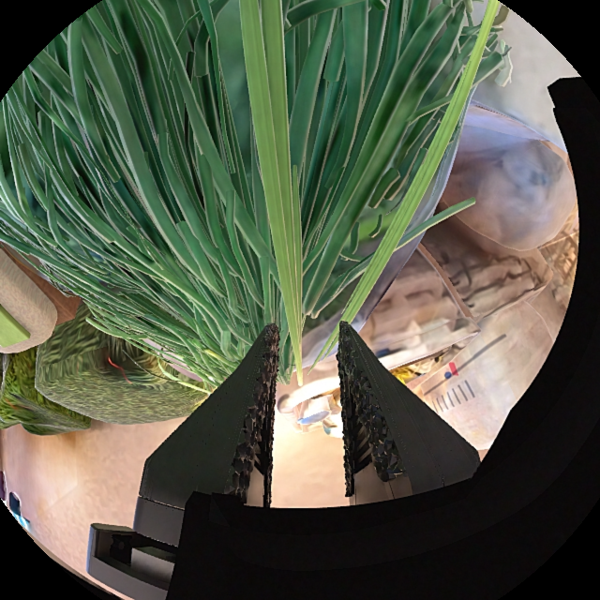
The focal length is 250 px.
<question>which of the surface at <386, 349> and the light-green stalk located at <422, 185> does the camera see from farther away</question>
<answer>That's the surface at <386, 349>.</answer>
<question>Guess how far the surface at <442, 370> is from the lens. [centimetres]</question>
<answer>The surface at <442, 370> sits about 73.1cm away.</answer>
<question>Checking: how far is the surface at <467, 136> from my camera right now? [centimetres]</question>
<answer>Roughly 45.8cm from the viewpoint.</answer>
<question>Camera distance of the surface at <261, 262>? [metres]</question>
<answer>Estimated at 0.130m.</answer>
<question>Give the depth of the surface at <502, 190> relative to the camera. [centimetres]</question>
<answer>Roughly 42.2cm from the viewpoint.</answer>
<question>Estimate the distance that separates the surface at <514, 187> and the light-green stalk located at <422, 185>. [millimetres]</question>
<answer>Around 597mm, point to point.</answer>
